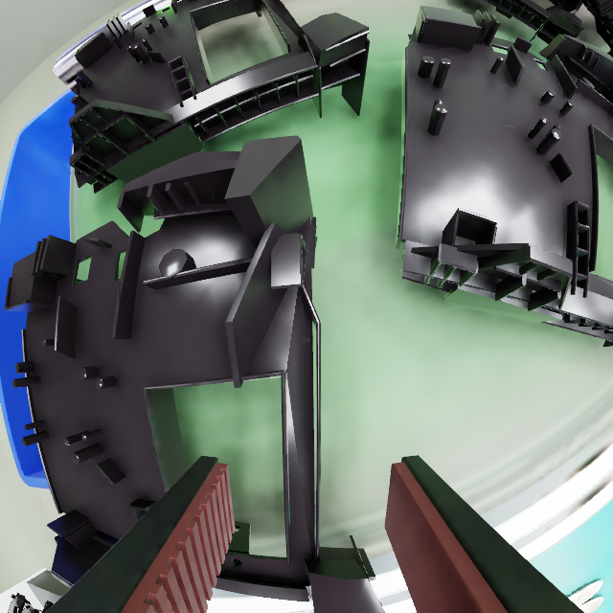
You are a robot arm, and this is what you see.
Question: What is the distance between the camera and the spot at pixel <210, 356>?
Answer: approximately 3.8 inches

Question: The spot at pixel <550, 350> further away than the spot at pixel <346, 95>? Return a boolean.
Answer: false

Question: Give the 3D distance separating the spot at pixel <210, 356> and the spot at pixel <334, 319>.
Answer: approximately 2.6 inches

